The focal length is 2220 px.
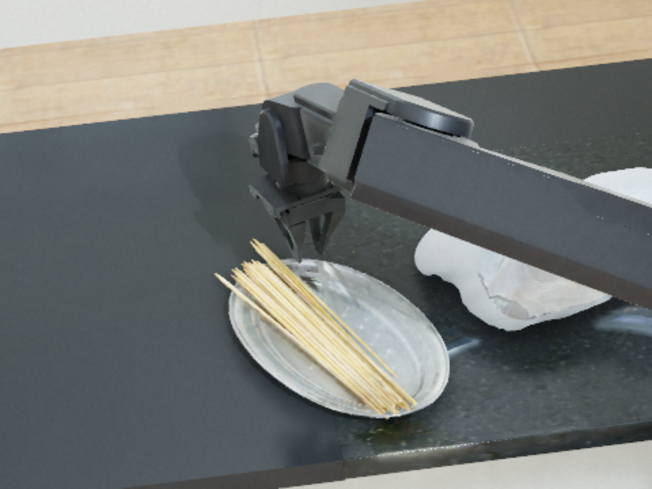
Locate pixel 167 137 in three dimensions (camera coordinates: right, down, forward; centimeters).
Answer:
(-20.9, -14.1, 293.3)

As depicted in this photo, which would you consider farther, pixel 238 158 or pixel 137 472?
pixel 238 158

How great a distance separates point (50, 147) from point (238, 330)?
520mm

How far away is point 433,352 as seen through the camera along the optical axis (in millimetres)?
2494

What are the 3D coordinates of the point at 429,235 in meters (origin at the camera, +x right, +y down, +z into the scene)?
(0.122, -0.010, 2.616)

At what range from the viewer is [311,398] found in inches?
95.70

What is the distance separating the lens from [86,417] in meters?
2.463

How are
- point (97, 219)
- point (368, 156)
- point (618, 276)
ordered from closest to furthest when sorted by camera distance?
point (618, 276) < point (368, 156) < point (97, 219)

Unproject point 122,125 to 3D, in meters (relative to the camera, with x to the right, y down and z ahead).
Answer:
(-0.271, -0.158, 2.964)

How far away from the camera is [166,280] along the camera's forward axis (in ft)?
8.753

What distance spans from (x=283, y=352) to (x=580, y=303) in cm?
34.2

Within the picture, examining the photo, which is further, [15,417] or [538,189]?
[15,417]

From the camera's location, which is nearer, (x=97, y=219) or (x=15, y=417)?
(x=15, y=417)

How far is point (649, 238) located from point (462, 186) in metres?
0.189

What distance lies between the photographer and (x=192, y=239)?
8.974 ft

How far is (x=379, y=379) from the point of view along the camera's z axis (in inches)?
96.27

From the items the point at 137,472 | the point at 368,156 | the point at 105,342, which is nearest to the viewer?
the point at 368,156

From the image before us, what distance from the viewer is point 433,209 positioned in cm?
202.6

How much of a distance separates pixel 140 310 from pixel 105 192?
265mm

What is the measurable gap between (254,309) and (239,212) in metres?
0.234

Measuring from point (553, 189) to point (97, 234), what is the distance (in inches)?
36.70

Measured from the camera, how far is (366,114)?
2.115 meters

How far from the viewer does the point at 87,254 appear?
8.931 feet
